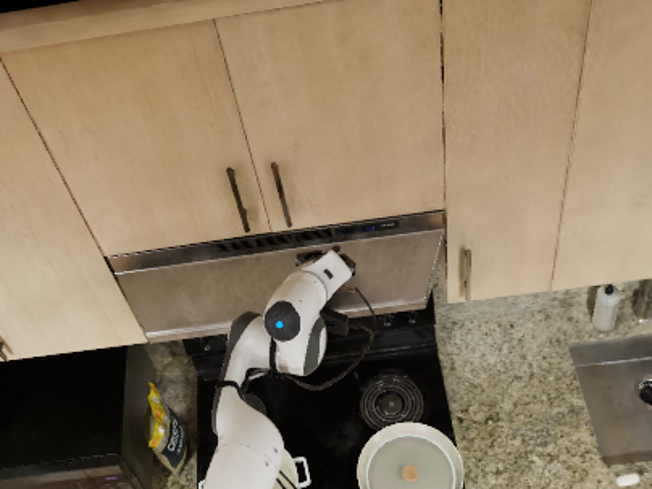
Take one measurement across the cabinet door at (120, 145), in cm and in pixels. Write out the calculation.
Actual span ≈ 38.4 cm
Edges: (56, 163), (240, 113)
Apparent span = sqrt((240 - 56)^2 + (163 - 113)^2) = 191 px
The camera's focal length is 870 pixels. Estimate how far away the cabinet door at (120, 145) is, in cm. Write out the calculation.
Distance = focal length * actual span / apparent span = 870 * 38.4 / 191 = 174.9 cm
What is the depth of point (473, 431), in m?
2.568
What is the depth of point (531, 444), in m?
2.516
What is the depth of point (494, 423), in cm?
257.4
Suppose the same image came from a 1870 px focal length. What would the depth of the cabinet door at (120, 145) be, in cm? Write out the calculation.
Distance = focal length * actual span / apparent span = 1870 * 38.4 / 191 = 376.0 cm
